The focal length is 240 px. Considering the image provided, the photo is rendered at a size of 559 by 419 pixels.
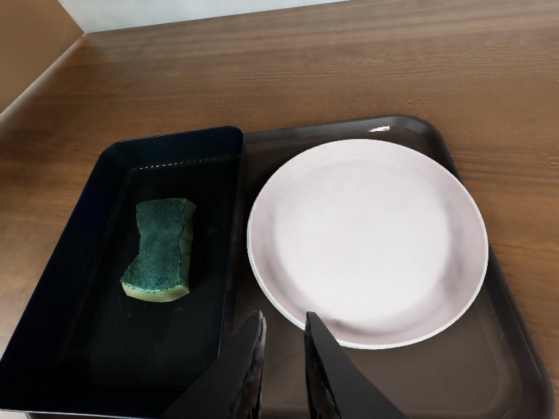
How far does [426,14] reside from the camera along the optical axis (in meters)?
0.403

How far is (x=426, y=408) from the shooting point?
169 millimetres

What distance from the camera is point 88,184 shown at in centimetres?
28.1

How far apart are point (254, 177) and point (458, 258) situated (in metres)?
0.214

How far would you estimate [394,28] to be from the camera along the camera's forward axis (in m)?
0.400

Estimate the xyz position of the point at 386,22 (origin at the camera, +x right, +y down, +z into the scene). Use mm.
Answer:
(181, -315, 412)

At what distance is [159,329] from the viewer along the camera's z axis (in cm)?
22.6

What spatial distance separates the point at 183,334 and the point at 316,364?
200 mm

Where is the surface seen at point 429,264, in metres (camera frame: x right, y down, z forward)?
(0.119, 0.044, 0.195)

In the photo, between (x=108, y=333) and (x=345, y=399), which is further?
(x=108, y=333)

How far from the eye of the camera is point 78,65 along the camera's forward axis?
54.9cm

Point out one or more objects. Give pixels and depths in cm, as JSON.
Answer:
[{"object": "green sponge", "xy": [159, 242], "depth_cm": 24.4}, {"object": "pale pink plate", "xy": [421, 256], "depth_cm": 19.9}]

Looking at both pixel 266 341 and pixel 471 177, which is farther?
pixel 471 177

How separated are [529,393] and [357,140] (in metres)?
0.223

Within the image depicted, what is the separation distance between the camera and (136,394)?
0.192 m

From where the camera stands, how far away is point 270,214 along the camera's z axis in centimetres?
24.4

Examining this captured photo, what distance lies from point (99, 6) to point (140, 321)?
731mm

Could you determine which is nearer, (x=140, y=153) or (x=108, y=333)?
(x=108, y=333)
